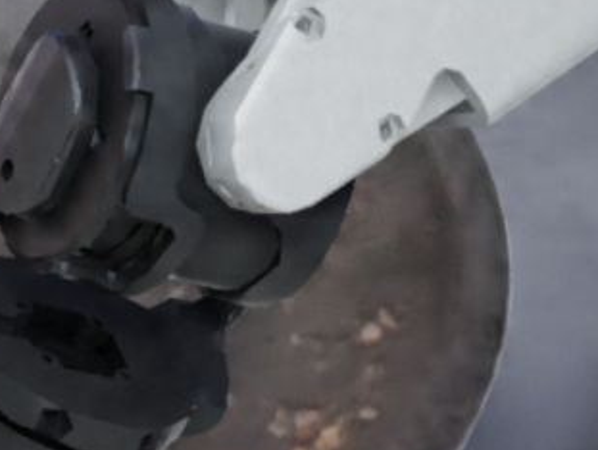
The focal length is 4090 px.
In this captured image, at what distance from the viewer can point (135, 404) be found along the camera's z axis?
2.968 ft

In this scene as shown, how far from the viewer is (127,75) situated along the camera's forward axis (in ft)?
2.796

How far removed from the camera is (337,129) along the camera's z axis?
861 millimetres

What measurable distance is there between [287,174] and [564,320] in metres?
0.504

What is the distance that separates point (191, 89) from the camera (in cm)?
85.8

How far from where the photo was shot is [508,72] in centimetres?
88.5

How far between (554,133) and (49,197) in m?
0.570

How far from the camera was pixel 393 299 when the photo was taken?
124.7cm

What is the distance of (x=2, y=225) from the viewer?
2.917 feet

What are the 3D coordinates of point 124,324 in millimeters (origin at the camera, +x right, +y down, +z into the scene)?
(-40, 23, 933)

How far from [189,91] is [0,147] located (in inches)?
1.90

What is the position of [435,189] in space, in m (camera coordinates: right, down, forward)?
(0.042, -0.011, 1.271)

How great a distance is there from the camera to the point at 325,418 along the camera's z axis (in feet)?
3.983

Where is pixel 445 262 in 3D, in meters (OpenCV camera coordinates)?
(0.045, 0.011, 1.248)

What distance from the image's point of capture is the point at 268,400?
1.231 meters
